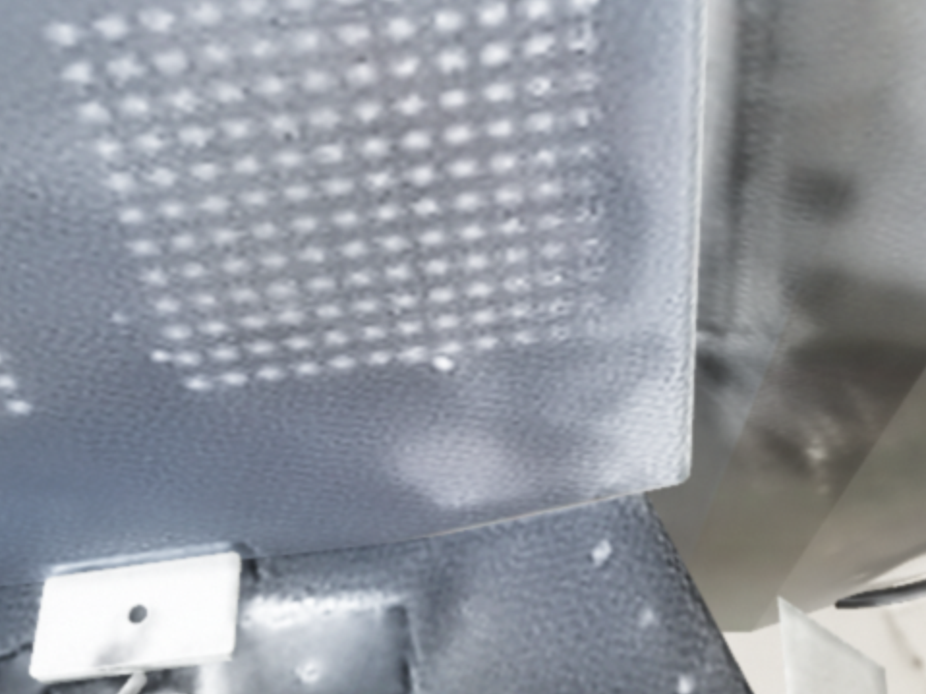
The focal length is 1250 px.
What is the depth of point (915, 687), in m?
0.595
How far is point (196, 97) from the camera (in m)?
0.168
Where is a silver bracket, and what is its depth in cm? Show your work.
Pixel: (93, 604)
Edges: (36, 631), (237, 605)
Size in pixels = √((237 - 36)² + (631 - 605)²) = 203 px
Real size ≈ 3.8 cm
Distance = focal length × real size / size in pixels = 1250 × 3.8 / 203 = 23.4 cm
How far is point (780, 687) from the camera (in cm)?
59.7
